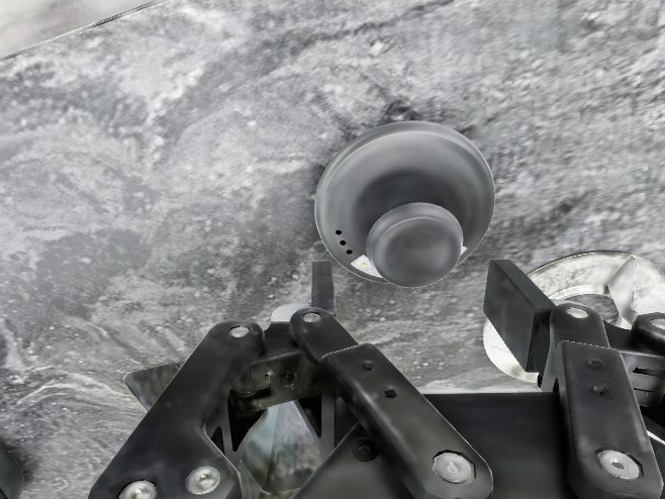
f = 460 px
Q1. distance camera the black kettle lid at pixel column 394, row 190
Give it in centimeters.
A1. Depth: 20 cm.

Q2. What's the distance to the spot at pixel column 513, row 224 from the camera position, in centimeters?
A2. Looks like 23 cm.

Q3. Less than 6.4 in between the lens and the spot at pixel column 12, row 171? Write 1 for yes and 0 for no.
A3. 0

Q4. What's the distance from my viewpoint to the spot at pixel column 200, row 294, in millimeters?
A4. About 251 mm from the camera.

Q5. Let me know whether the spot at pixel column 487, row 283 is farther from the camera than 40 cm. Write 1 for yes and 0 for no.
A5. 0

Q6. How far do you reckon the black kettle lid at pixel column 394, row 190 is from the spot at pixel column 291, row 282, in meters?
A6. They're about 0.08 m apart.

